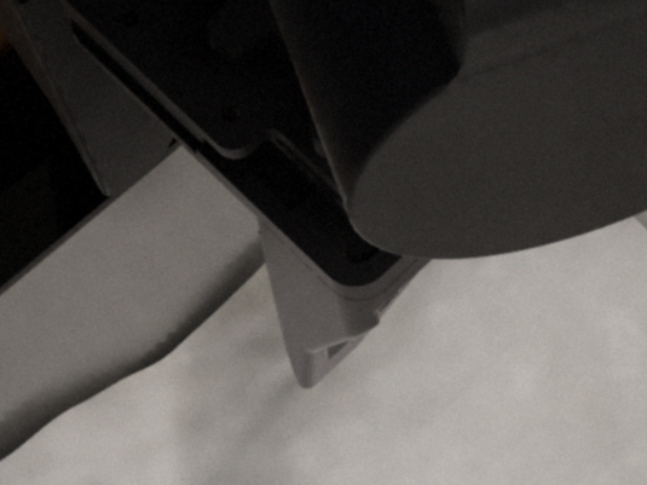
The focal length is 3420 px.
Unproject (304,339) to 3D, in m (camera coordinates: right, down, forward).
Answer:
(-0.003, 0.014, 0.508)

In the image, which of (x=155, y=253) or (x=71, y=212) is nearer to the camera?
(x=155, y=253)

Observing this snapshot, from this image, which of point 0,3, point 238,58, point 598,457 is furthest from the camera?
point 598,457

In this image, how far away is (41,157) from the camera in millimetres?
812

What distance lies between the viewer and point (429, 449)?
0.549 meters

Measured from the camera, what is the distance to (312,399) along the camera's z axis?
556 mm

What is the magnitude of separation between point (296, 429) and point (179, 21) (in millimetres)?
111

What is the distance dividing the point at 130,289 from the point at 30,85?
0.664 ft

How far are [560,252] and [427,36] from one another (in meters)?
0.222

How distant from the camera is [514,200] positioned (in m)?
0.366

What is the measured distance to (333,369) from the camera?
559mm

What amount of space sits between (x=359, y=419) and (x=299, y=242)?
9.7 cm

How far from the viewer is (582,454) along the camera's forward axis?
547mm

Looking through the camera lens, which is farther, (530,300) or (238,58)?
(530,300)

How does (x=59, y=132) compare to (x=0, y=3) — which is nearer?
(x=0, y=3)

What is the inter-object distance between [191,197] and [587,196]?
0.225 m

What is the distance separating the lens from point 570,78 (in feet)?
1.125

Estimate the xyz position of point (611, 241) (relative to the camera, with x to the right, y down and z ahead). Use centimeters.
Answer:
(4.7, 0.0, 55.3)

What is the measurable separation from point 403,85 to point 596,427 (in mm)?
218

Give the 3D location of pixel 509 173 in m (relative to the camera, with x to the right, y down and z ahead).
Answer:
(0.020, -0.007, 0.359)

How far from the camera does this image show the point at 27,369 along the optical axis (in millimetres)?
576

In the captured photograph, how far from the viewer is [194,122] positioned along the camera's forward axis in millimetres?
456

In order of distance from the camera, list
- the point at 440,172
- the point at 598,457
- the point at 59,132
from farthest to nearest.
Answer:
the point at 59,132, the point at 598,457, the point at 440,172
